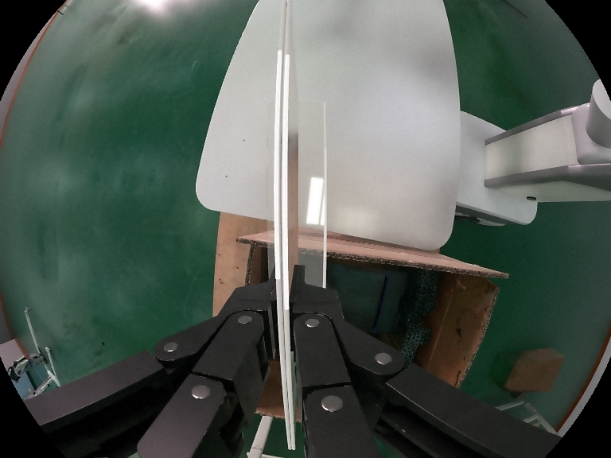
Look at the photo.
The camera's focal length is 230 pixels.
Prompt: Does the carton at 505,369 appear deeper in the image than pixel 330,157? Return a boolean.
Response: True

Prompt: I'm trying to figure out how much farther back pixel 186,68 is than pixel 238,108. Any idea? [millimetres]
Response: Approximately 749 millimeters.

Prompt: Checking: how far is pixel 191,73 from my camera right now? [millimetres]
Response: Approximately 1213 millimeters.

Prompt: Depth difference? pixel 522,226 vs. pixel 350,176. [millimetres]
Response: Approximately 597 millimeters.

